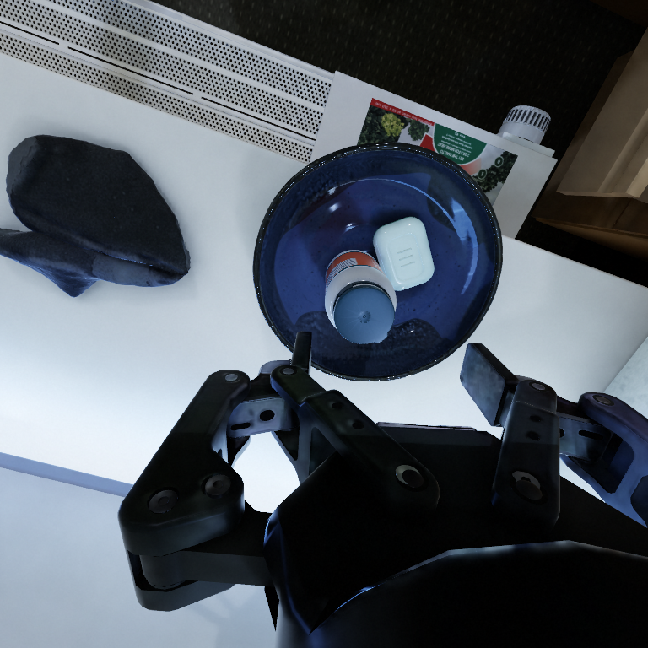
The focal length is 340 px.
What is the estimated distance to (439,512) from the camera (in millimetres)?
70

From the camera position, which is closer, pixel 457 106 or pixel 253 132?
pixel 253 132

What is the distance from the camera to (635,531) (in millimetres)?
69

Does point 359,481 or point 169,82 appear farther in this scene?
point 169,82

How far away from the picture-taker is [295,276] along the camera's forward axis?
0.990 ft

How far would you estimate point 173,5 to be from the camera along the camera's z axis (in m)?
0.85

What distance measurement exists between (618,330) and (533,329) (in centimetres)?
8.5

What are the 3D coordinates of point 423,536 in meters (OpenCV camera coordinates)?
(0.019, 0.041, 0.065)

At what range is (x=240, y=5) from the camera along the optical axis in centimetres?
85.0

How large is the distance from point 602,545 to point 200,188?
1.070ft

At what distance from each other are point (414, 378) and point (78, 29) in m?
0.56

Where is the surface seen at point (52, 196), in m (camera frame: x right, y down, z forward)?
(-0.215, -0.101, 0.266)

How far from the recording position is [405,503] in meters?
0.07

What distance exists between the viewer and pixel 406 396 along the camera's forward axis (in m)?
0.38

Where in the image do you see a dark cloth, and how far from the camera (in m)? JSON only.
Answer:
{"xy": [72, 189], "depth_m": 0.268}

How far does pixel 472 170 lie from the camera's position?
437 mm

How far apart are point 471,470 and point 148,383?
1.239 ft

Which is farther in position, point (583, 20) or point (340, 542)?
point (583, 20)

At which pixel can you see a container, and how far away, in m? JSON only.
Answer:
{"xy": [360, 268], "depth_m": 0.227}
